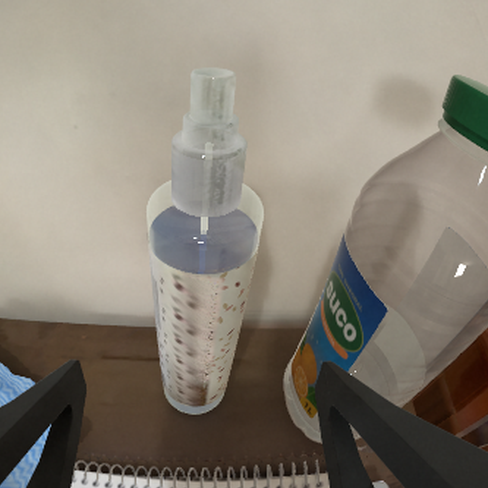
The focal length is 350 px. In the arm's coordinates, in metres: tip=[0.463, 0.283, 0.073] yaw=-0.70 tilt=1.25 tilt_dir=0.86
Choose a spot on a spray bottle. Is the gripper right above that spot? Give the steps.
Spray bottle: at (182, 242)
Where the gripper would land: (196, 466)
Error right in the picture ≈ -0.007 m
Error up in the picture ≈ 0.041 m
Picture right, in the arm's axes = (cos(yaw), sin(yaw)) = (cos(-0.70), sin(-0.70)) = (0.765, -0.644)
Picture up, in the arm's axes = (-sin(yaw), cos(yaw)) = (0.644, 0.765)
Move = error right · picture right + error up · picture up = -0.007 · (0.765, -0.644) + 0.041 · (0.644, 0.765) = (0.021, 0.036) m
New position = tip + move = (0.463, 0.283) + (0.021, 0.036) = (0.484, 0.319) m
Distance to move = √(0.021² + 0.036²) = 0.042 m
Lined up (within 0.02 m)? 0.042 ≥ 0.02, so no
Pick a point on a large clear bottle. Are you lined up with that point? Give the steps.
Large clear bottle: at (408, 242)
Where the gripper would land: (196, 466)
Error right in the picture ≈ 0.070 m
Error up in the picture ≈ 0.029 m
Picture right, in the arm's axes = (cos(yaw), sin(yaw)) = (cos(-0.70), sin(-0.70)) = (0.765, -0.644)
Picture up, in the arm's axes = (-sin(yaw), cos(yaw)) = (0.644, 0.765)
Move = error right · picture right + error up · picture up = 0.070 · (0.765, -0.644) + 0.029 · (0.644, 0.765) = (0.072, -0.023) m
New position = tip + move = (0.463, 0.283) + (0.072, -0.023) = (0.535, 0.260) m
Distance to move = √(0.072² + (-0.023)²) = 0.076 m
Lined up (within 0.02 m)? 0.076 ≥ 0.02, so no
